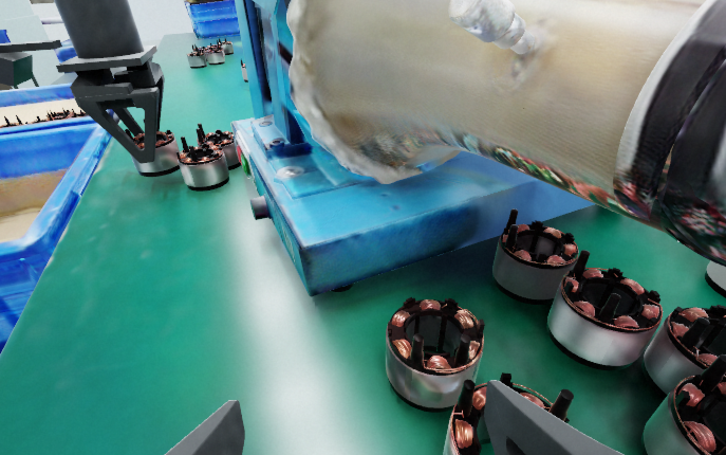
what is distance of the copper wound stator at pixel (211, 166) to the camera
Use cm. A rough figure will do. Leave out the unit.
39
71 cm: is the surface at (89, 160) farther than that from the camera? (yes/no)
No.
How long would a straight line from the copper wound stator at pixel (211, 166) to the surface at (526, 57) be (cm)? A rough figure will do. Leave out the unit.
34
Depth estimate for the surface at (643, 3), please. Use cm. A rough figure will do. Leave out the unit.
12
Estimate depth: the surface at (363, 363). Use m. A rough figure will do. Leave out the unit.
0.21
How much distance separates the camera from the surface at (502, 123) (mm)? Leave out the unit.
158
